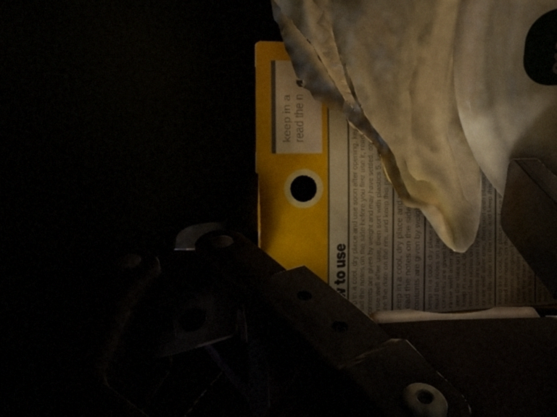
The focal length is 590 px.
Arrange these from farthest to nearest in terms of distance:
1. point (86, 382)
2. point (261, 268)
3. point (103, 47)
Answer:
1. point (103, 47)
2. point (261, 268)
3. point (86, 382)

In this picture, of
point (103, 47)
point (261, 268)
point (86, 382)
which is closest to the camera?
point (86, 382)

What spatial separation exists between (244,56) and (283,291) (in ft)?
0.39

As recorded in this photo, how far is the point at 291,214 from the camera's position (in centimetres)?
15.8

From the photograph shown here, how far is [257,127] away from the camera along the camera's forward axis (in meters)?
0.16

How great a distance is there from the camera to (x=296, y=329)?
90 millimetres

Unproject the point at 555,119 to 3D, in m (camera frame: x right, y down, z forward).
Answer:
(0.075, -0.024, 0.161)

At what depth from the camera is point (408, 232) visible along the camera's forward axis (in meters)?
0.17

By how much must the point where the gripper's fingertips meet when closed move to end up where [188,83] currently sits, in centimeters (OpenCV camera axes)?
(-5.7, -3.1, 0.7)

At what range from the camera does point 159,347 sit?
0.12m

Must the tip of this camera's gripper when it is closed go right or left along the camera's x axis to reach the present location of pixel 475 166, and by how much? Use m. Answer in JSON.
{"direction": "right", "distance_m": 0.027}

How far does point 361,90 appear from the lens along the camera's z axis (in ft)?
0.39

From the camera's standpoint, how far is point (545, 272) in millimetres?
145

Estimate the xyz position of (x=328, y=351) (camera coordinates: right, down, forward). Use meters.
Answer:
(0.007, 0.021, 0.086)

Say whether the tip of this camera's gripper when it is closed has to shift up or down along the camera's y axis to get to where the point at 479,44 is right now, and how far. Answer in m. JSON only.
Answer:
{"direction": "up", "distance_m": 0.034}

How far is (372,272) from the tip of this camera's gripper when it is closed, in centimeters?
2.7

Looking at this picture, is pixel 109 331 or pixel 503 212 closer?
pixel 109 331

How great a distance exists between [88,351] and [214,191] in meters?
0.09

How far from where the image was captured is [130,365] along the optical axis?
123mm

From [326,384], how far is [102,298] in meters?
0.04

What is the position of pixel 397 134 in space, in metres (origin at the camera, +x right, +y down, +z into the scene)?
(0.027, -0.017, 0.133)

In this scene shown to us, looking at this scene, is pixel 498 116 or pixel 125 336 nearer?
pixel 125 336

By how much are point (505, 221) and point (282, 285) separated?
0.306ft

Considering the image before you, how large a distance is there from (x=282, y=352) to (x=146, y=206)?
7.3 cm

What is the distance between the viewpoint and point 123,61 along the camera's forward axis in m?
0.16

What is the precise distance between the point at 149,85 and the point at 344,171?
0.200 feet

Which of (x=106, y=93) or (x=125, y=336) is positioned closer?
(x=125, y=336)
